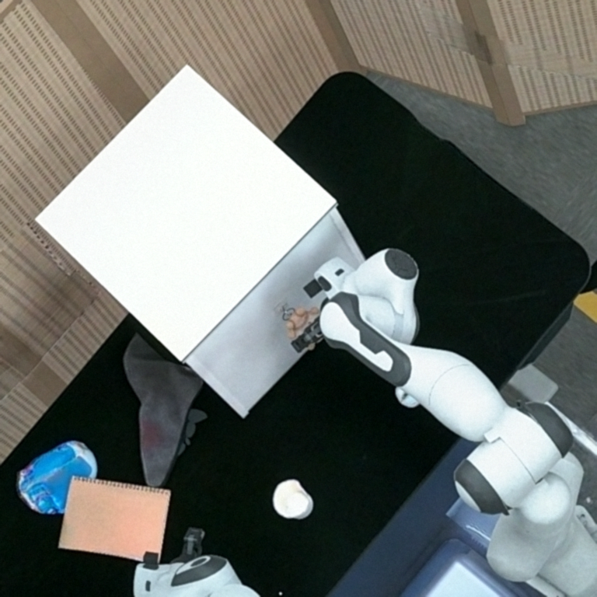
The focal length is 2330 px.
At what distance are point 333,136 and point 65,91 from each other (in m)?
0.711

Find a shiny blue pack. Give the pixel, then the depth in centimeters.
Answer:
[48, 491], 476.0 centimeters

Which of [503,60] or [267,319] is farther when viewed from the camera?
[503,60]

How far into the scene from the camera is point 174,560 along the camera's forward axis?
14.521 feet

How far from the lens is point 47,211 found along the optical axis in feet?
14.170

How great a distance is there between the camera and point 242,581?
4.662 m

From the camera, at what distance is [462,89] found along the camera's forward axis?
17.965 feet

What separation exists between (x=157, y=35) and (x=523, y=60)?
996 mm

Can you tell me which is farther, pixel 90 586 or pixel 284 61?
pixel 284 61

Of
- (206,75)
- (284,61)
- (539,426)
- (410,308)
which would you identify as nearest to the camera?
(539,426)

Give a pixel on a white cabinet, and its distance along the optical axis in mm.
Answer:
(185, 161), 4292 mm

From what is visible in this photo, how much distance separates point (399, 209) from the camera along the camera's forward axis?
4799 millimetres

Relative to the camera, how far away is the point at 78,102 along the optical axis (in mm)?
4444

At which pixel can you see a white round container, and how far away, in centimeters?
[291, 497], 467.9 centimeters

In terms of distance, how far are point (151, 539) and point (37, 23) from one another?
1.147 m

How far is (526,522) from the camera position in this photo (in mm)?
3981

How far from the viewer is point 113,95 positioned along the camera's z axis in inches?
178.28

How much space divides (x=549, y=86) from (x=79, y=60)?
1.436 metres

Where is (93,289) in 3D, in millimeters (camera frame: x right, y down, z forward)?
(-446, -19, 5088)

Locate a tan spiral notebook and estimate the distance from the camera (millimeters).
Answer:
[134,507], 4728 millimeters

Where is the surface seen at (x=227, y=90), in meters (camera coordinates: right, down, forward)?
(-0.154, -0.449, 5.038)
